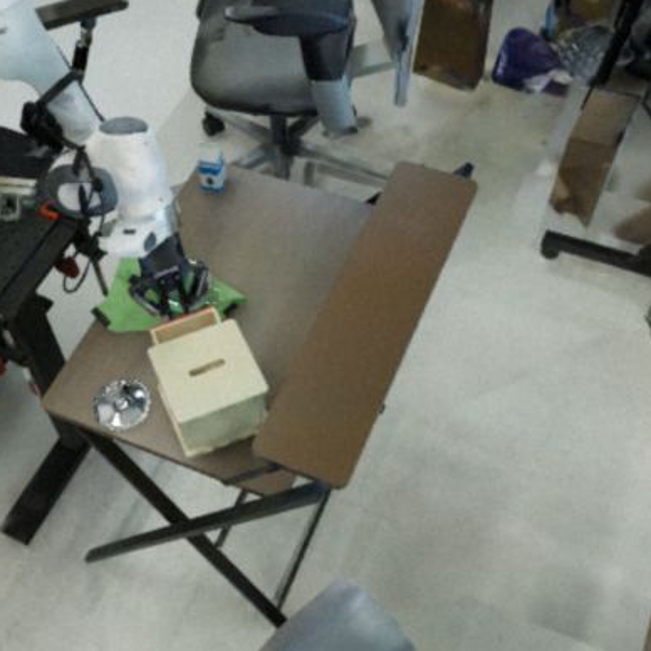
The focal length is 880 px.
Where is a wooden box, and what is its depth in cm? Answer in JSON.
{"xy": [212, 383], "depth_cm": 133.8}
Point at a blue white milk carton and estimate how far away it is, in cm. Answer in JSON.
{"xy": [208, 160], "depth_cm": 164.1}
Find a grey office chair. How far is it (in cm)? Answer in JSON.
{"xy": [281, 76], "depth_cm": 215.8}
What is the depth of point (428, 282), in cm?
139.2
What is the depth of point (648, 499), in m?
2.040
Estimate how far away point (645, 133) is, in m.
2.679
